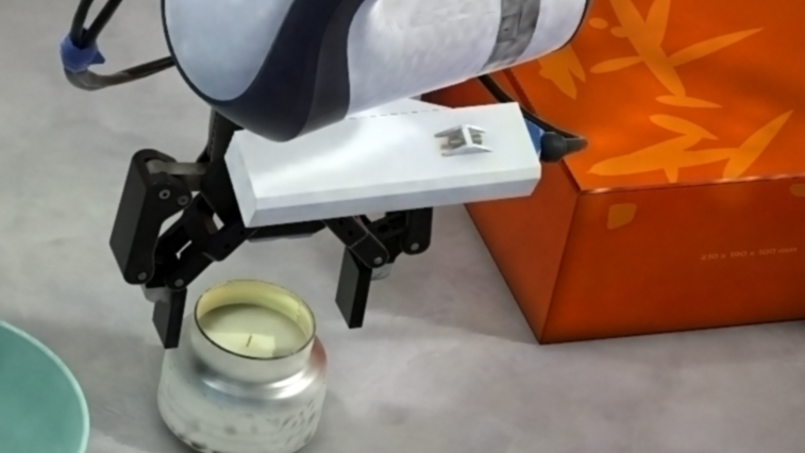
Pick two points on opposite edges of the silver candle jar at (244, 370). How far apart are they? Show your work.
Physical span ≈ 7.9 cm
Edges: (164, 355), (326, 387)
Span in pixels = √((326 - 164)² + (387 - 355)²) = 165 px
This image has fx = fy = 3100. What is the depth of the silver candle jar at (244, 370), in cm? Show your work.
Depth = focal length · physical span / span in pixels = 3100 · 7.9 / 165 = 148.4 cm
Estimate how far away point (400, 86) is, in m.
1.22
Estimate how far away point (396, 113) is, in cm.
133.8
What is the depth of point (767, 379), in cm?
160.4
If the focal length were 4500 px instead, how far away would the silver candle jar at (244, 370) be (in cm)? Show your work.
Depth = focal length · physical span / span in pixels = 4500 · 7.9 / 165 = 215.5 cm
